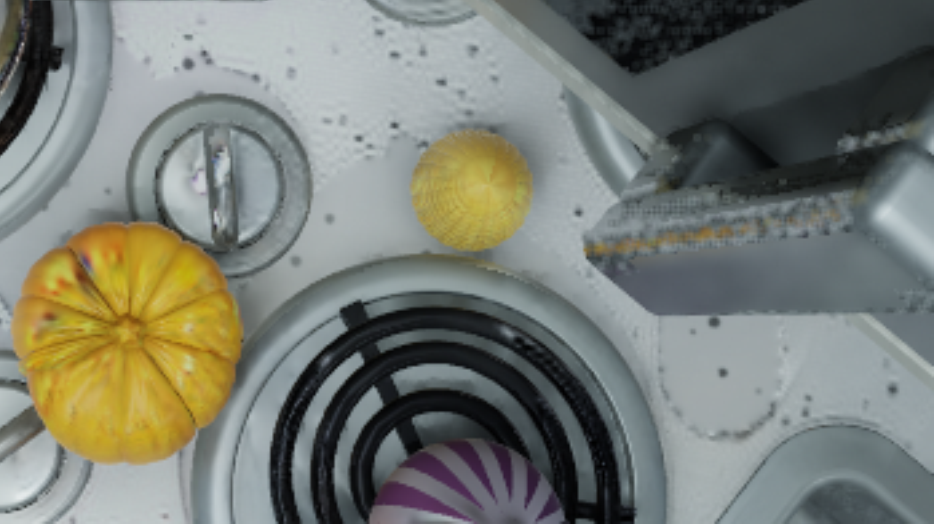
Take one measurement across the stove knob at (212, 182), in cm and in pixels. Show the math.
Actual size ≈ 3.5 cm
Edges: (163, 158), (275, 213)
Size in pixels = √((275 − 163)² + (213 − 158)²) = 125 px
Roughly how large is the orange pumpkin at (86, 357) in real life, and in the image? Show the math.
Actual size ≈ 6.2 cm
Edges: (38, 259), (138, 464)
Size in pixels = √((138 − 38)² + (464 − 259)²) = 228 px
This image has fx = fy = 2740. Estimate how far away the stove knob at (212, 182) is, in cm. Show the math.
Distance = focal length × actual size / size in pixels = 2740 × 3.5 / 125 = 76.7 cm
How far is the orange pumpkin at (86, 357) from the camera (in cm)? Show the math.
Distance = focal length × actual size / size in pixels = 2740 × 6.2 / 228 = 74.5 cm
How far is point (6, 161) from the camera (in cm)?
77.5
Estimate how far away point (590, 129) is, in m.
0.78
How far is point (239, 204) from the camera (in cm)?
77.3
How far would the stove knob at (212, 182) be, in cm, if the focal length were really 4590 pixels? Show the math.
Distance = focal length × actual size / size in pixels = 4590 × 3.5 / 125 = 128.5 cm
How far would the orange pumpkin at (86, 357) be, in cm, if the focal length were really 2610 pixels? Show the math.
Distance = focal length × actual size / size in pixels = 2610 × 6.2 / 228 = 71.0 cm
